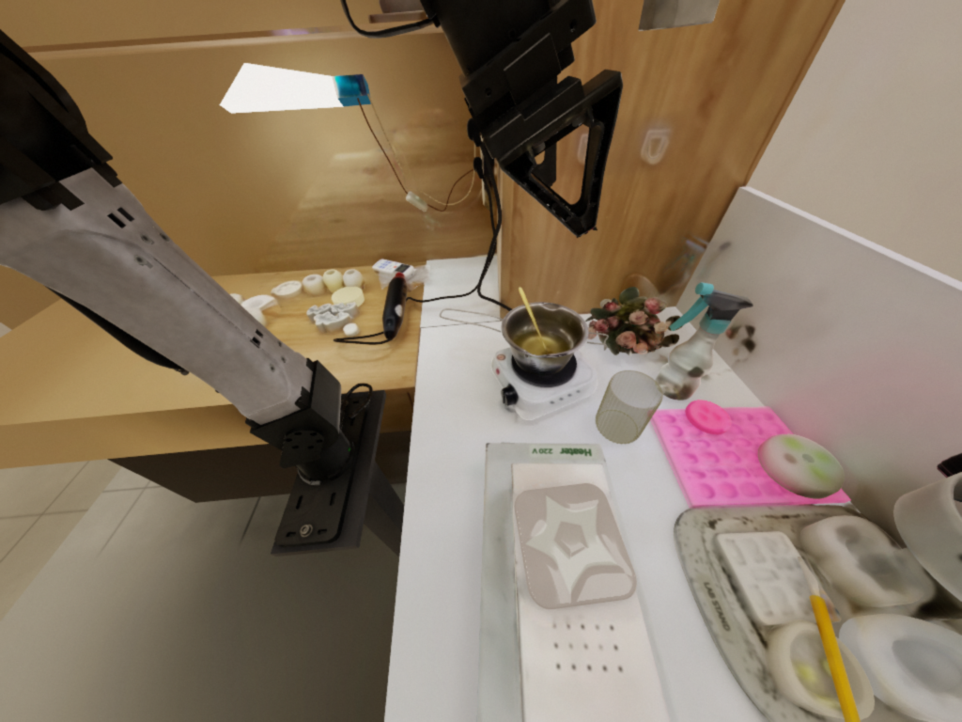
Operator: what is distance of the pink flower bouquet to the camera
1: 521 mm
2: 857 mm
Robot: 1
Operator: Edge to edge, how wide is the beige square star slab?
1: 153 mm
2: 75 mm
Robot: 2
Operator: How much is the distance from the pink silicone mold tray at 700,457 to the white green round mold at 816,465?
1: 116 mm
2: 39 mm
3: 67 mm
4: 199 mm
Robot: 1
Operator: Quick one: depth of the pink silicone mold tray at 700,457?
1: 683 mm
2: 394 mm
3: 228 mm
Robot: 2
